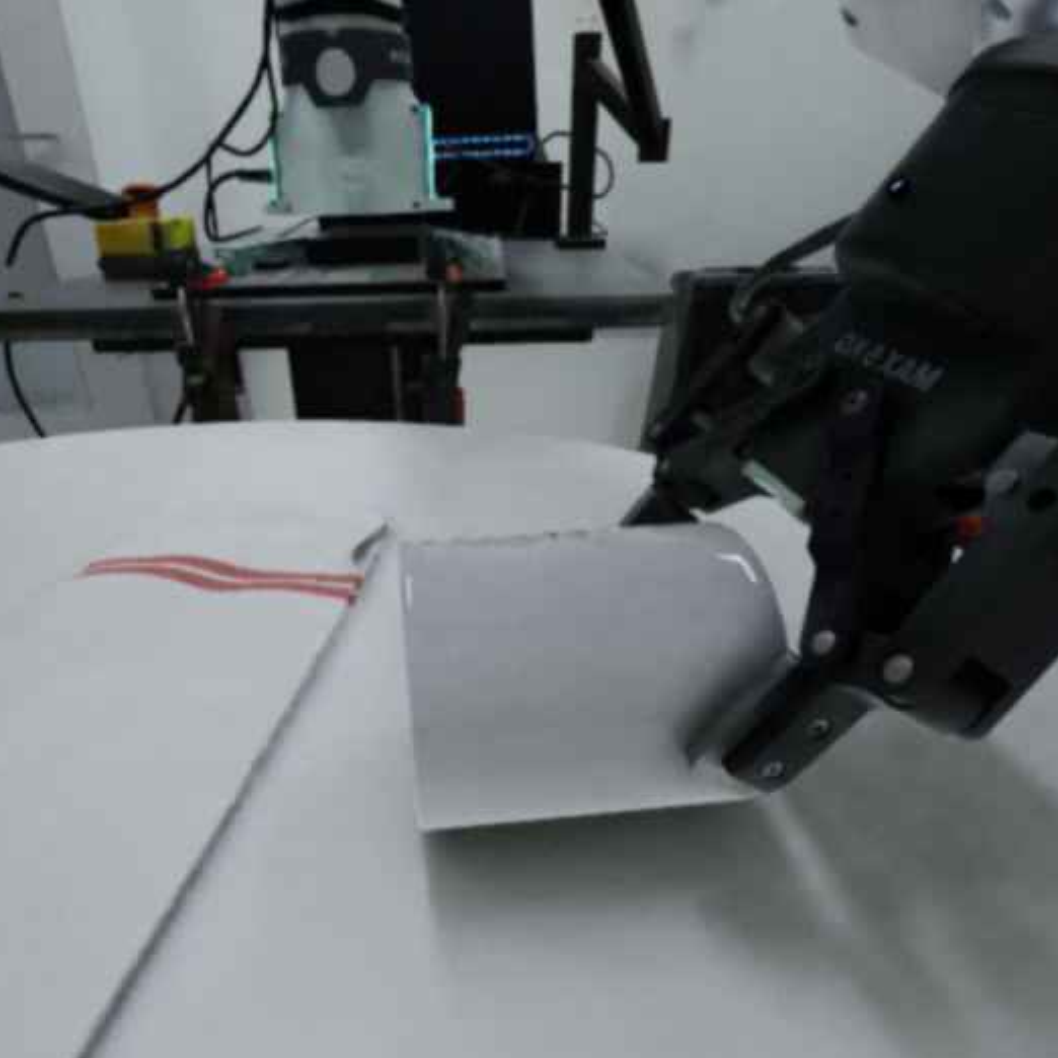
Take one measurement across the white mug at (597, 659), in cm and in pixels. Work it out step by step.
Physical span ≈ 7.6 cm
Opposite edges: (588, 529), (608, 812)
Span in the image = √((608 − 588)² + (812 − 529)²) = 284 px
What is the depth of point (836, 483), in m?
0.174
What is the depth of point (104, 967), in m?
0.183
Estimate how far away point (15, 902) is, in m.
0.202
